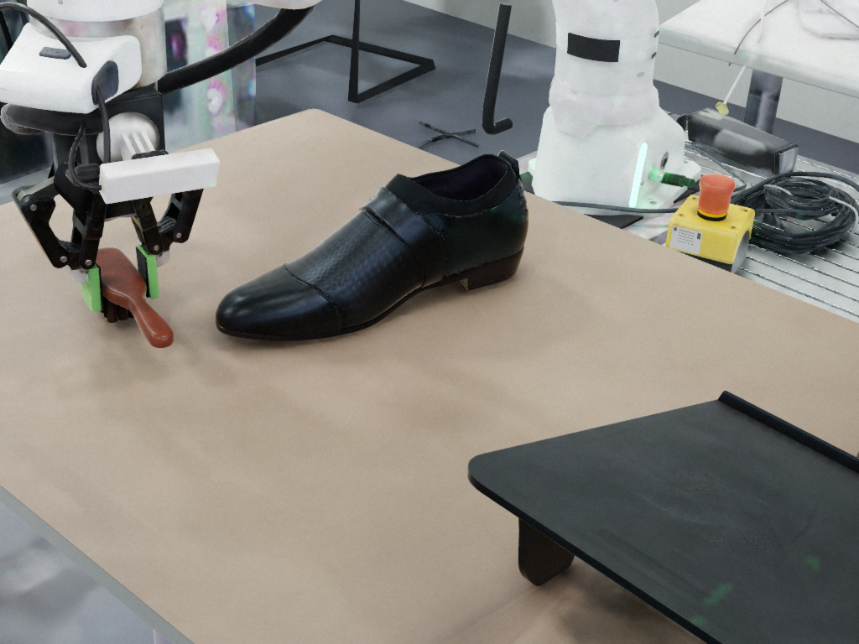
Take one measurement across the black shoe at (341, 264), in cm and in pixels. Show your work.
Real size ~ 26.1 cm
Opposite edges: (217, 307), (526, 201)
Size in the image = sqrt((526 - 217)**2 + (307 - 201)**2) = 327 px
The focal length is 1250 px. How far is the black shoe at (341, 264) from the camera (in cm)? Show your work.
Depth = focal length * real size / size in the image = 1250 * 26.1 / 327 = 99.8 cm
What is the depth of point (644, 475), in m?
0.648
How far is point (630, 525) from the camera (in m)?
0.590
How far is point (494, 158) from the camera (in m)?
1.018
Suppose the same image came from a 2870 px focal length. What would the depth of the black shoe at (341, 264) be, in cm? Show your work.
Depth = focal length * real size / size in the image = 2870 * 26.1 / 327 = 229.1 cm
